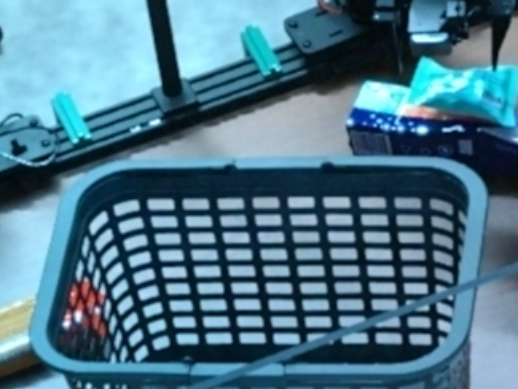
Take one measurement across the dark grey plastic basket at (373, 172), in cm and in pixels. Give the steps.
True span ≈ 45.3 cm
Edges: (30, 319), (450, 161)
Span in the image = √((450 - 30)² + (319 - 161)²) = 449 px
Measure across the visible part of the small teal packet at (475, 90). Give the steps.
True span ≈ 11.4 cm
Edges: (411, 83), (516, 96)
Span in the image = √((516 - 411)² + (96 - 83)²) = 106 px
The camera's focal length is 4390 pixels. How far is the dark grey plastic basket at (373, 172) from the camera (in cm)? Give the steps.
Depth = focal length · true span / span in the image = 4390 · 45.3 / 449 = 442.9 cm
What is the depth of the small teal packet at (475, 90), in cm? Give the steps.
Depth = focal length · true span / span in the image = 4390 · 11.4 / 106 = 472.1 cm
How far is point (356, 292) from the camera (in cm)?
452.8
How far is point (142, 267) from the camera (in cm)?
455.2
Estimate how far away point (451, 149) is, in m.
4.780
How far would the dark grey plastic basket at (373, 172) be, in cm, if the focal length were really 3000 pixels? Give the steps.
Depth = focal length · true span / span in the image = 3000 · 45.3 / 449 = 302.7 cm
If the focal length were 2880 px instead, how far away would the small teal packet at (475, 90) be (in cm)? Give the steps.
Depth = focal length · true span / span in the image = 2880 · 11.4 / 106 = 309.7 cm
